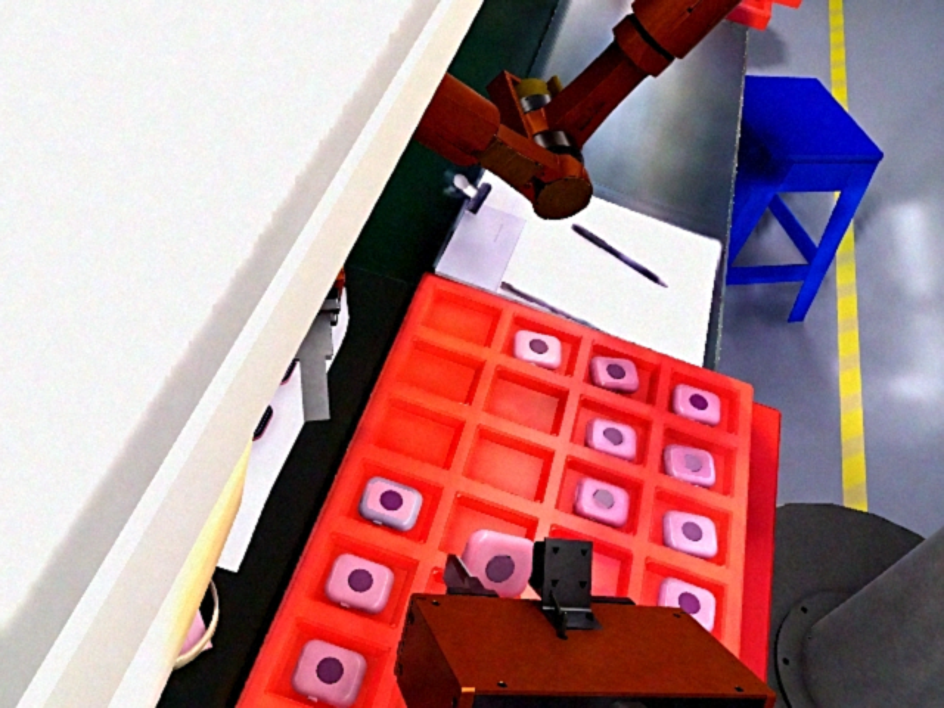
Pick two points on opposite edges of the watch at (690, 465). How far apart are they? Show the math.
Real size ≈ 4.6 cm
Edge pixels: (663, 460), (715, 471)
Size in the image = √((715 − 663)² + (471 − 460)²) = 53 px
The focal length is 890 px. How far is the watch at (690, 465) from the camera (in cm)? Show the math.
Distance = focal length × real size / size in the image = 890 × 4.6 / 53 = 77.2 cm
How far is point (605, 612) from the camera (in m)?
0.455
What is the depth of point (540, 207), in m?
0.836
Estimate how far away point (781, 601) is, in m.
1.236
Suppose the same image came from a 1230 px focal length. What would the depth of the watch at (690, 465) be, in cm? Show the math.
Distance = focal length × real size / size in the image = 1230 × 4.6 / 53 = 106.8 cm
